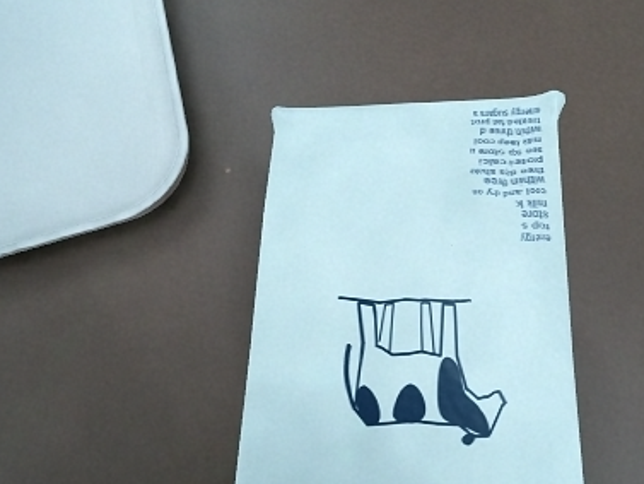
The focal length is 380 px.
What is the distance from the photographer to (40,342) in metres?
0.179

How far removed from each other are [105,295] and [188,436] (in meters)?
0.070

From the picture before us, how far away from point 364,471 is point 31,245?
0.537ft

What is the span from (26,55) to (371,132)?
0.706ft

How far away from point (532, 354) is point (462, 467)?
0.089 feet

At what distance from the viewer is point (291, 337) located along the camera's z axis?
0.085m

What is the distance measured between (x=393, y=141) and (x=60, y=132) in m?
0.181

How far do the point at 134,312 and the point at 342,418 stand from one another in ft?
0.412

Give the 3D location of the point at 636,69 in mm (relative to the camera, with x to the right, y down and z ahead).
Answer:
(158, -85, 162)

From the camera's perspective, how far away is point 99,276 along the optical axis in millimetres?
183

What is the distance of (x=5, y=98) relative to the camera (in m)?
0.219

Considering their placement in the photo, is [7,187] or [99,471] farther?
[7,187]

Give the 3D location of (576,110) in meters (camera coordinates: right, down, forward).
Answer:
(0.124, -0.063, 0.162)

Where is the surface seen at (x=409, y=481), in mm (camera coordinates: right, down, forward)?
(19, 49, 72)

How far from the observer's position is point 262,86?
0.199 metres

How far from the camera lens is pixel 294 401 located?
0.082 meters

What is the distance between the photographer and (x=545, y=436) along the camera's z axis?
0.221 ft

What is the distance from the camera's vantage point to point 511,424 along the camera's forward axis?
0.069m

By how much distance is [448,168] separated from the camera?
87 millimetres
